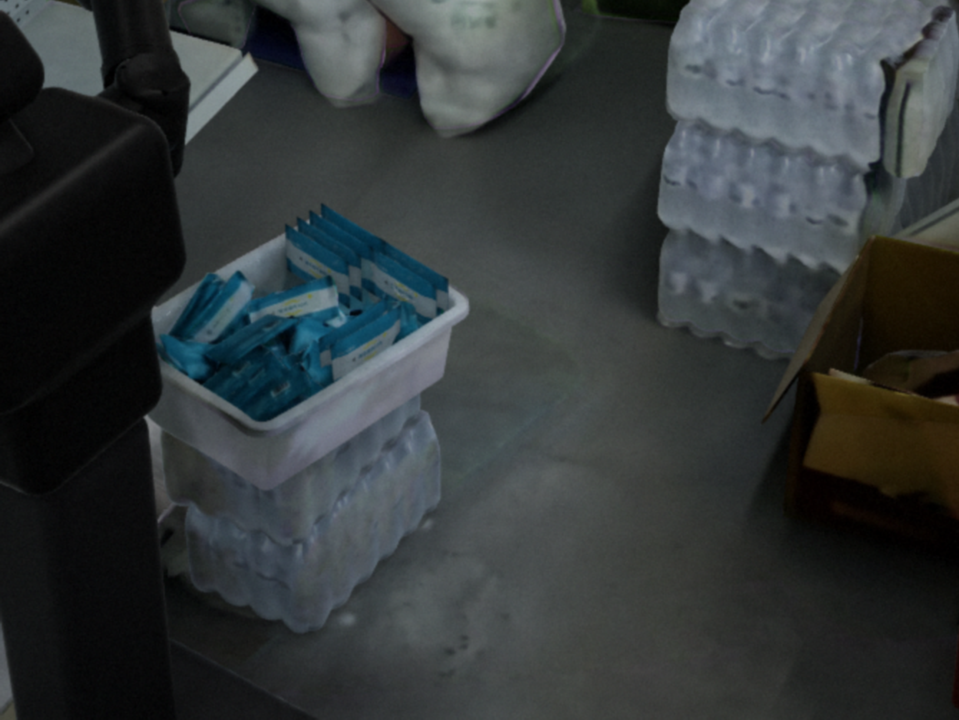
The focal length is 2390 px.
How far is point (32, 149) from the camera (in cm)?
257.0
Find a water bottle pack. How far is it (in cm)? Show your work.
Pixel: (824, 205)
Opposite edges: (660, 171), (890, 229)
Apparent span = sqrt((890 - 660)^2 + (229 - 171)^2) = 237 px
Physical span: about 40.3 cm
Depth = focal length * physical span / apparent span = 2390 * 40.3 / 237 = 406.4 cm
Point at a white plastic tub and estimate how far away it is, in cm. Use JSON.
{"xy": [426, 359], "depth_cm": 346.9}
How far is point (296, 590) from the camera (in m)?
3.60
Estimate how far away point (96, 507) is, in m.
2.78
